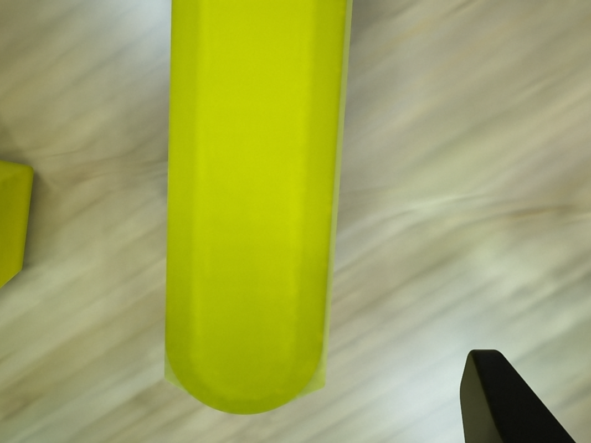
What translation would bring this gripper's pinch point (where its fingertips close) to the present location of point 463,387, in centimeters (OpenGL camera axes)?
(4.3, -0.2, 0.0)

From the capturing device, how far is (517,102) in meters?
0.215

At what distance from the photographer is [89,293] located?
0.225m

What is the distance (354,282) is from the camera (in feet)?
0.741

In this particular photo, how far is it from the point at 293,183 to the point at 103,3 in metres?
0.113

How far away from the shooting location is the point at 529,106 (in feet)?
0.705

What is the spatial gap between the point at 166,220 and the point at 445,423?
0.105m

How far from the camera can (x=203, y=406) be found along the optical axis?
0.768 feet

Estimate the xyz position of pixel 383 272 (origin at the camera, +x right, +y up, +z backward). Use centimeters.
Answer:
(2.6, -1.5, -22.5)

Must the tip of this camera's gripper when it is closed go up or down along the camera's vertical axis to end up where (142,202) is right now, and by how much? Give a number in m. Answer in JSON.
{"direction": "up", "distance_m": 0.027}

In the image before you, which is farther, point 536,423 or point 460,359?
point 460,359

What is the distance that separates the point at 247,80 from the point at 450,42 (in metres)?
0.110

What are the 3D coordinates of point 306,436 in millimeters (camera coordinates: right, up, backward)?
(3, -66, -237)

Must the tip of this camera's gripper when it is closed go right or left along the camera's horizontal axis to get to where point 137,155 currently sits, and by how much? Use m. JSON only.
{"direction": "left", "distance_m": 0.026}

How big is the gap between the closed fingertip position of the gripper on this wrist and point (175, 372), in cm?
2.1

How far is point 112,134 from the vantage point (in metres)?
0.215

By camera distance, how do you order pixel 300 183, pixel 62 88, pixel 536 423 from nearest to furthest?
pixel 536 423, pixel 300 183, pixel 62 88

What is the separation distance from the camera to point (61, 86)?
21.2 centimetres

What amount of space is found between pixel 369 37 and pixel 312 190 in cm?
10.0

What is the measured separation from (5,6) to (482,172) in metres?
0.139

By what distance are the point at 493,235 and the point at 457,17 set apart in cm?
6.2

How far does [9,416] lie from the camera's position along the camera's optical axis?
23.4 cm

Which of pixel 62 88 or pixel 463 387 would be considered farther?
pixel 62 88

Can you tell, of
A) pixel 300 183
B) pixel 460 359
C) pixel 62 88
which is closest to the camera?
pixel 300 183

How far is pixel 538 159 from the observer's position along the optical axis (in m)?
0.218

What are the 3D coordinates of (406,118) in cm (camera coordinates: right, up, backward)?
(3.1, 2.9, -21.5)

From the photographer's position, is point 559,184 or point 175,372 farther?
point 559,184
